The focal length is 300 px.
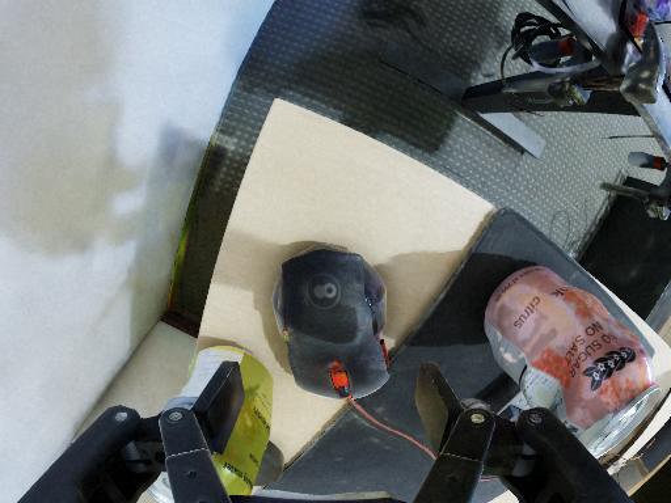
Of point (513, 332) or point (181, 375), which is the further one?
point (181, 375)

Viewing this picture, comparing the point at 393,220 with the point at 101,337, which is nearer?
the point at 393,220

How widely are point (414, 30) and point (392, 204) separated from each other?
0.89 meters

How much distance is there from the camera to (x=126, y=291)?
0.65m

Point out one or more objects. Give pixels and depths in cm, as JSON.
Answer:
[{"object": "black computer mouse", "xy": [309, 294], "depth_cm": 15.3}, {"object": "red soda can", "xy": [570, 372], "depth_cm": 10.2}]

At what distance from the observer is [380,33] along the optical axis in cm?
73.8

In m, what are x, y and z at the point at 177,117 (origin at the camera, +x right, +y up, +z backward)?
(-0.365, 0.311, -0.576)

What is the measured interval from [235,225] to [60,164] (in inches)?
14.72

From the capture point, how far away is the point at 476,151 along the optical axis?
2.871 ft

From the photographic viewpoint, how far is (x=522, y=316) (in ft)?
0.48

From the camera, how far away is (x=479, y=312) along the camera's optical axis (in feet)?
0.61

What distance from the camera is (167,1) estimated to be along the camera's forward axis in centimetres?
31.5

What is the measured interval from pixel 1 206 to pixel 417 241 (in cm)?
46.4

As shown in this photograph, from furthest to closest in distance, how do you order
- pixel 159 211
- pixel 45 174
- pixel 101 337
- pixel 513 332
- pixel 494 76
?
1. pixel 494 76
2. pixel 159 211
3. pixel 101 337
4. pixel 45 174
5. pixel 513 332

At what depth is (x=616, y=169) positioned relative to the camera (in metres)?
0.86

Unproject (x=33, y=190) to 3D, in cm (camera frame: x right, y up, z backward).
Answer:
(-40.9, 8.2, -24.9)

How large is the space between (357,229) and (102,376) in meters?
0.86

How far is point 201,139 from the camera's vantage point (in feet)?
2.51
